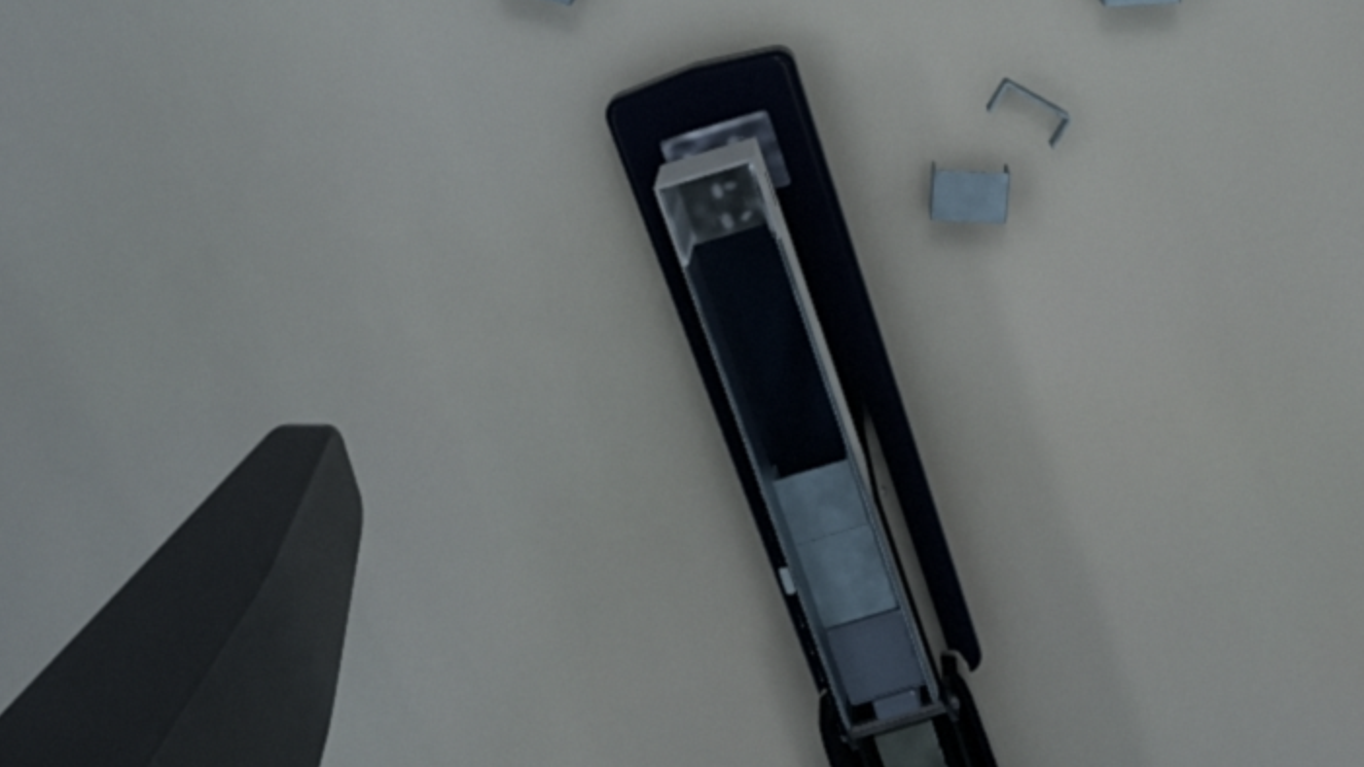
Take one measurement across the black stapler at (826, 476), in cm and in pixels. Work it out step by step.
Real size ≈ 3.1 cm
Edges: (747, 503), (918, 446)
Apparent size = sqrt((918 - 747)^2 + (503 - 446)^2) = 180 px
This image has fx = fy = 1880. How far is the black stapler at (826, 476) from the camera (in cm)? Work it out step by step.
Distance = focal length * real size / apparent size = 1880 * 3.1 / 180 = 32.4 cm
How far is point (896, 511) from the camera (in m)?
0.314
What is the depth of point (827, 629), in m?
0.305
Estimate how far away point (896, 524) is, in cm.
30.8
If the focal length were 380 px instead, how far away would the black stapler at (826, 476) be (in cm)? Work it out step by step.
Distance = focal length * real size / apparent size = 380 * 3.1 / 180 = 6.5 cm
